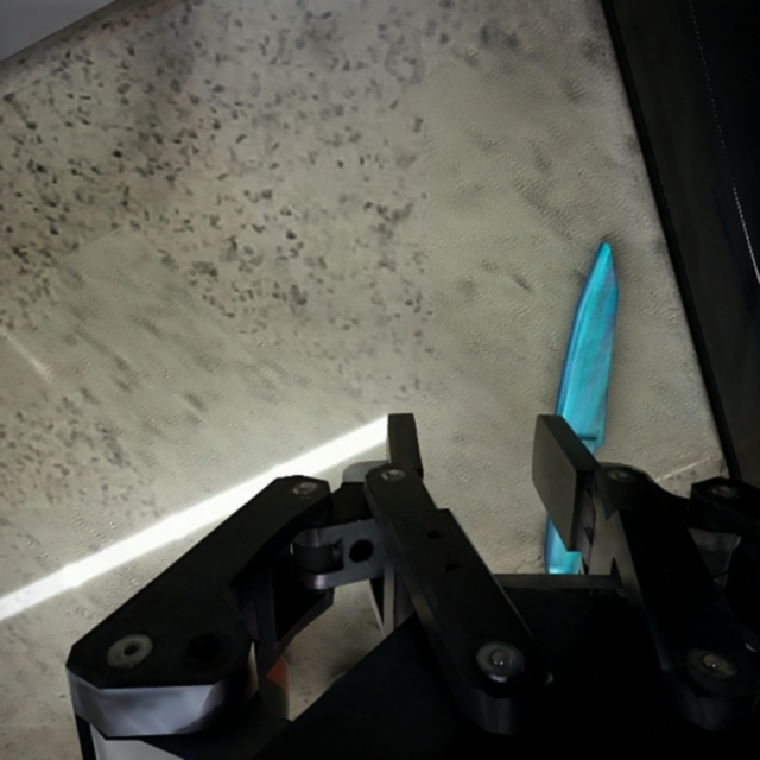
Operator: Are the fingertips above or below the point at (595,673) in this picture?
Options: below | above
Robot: above
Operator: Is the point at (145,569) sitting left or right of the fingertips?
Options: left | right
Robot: left
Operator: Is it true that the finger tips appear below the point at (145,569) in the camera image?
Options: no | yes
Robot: no
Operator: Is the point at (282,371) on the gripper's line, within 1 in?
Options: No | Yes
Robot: No
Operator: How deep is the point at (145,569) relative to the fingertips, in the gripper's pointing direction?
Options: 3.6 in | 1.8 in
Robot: 3.6 in
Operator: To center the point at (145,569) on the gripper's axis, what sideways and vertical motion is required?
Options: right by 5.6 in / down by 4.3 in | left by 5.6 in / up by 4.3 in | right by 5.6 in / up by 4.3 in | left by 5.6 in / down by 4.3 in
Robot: left by 5.6 in / down by 4.3 in
